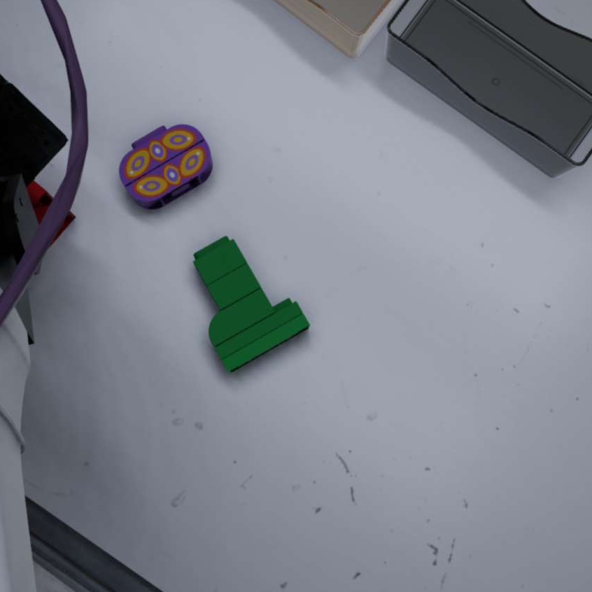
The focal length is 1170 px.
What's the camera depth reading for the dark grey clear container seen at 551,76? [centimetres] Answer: 84.3cm
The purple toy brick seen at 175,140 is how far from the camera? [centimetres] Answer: 80.4cm
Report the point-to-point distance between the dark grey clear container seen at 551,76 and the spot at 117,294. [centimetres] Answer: 34.8cm
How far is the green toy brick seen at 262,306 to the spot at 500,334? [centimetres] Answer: 17.2cm
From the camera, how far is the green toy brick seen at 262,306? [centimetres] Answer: 79.3cm
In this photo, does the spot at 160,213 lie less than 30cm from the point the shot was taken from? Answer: no
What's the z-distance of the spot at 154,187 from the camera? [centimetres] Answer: 80.0cm
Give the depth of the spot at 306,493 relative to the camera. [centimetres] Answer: 81.3cm
